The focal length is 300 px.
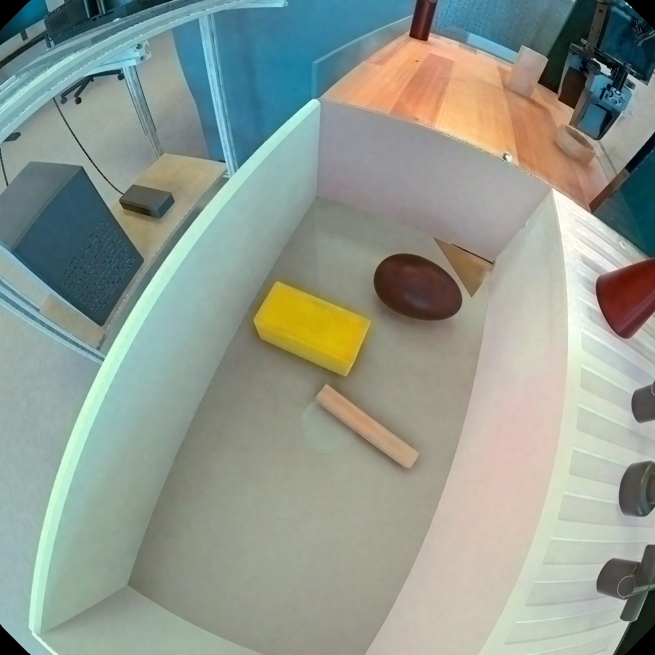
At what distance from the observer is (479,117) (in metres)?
0.171

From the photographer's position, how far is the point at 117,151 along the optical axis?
3.087ft

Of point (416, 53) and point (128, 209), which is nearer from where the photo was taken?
point (416, 53)

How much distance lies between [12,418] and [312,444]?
0.992 meters

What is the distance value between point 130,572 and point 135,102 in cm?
86.7

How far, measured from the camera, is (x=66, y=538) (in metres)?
0.068

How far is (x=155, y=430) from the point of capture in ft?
0.420

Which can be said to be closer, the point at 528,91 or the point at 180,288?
the point at 180,288

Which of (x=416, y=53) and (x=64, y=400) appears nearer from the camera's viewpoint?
(x=416, y=53)

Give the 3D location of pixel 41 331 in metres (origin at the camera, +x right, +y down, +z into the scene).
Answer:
(-0.853, 0.012, 0.624)

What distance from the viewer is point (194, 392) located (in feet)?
0.530

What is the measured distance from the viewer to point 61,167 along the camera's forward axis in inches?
11.36

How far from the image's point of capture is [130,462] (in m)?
0.111

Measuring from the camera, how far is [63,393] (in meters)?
0.569

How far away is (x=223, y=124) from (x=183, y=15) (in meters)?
0.378

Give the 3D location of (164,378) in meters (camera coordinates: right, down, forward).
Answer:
(-0.075, 0.024, 0.125)

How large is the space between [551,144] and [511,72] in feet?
0.427
